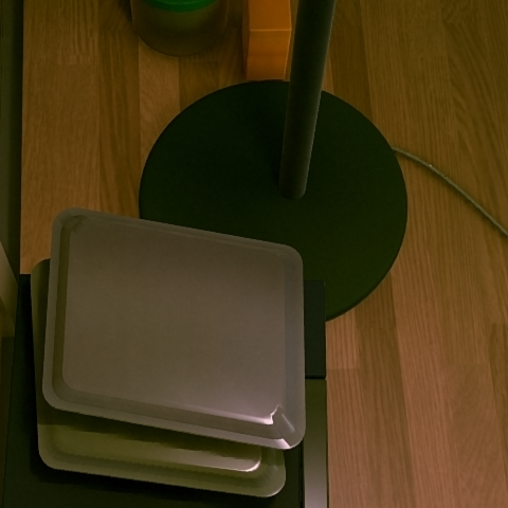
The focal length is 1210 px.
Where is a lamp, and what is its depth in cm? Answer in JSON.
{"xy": [312, 44], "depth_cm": 107.9}
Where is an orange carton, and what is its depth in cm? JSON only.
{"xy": [266, 17], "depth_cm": 139.9}
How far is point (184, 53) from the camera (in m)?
1.50
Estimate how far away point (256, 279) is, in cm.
101.4
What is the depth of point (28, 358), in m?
1.11
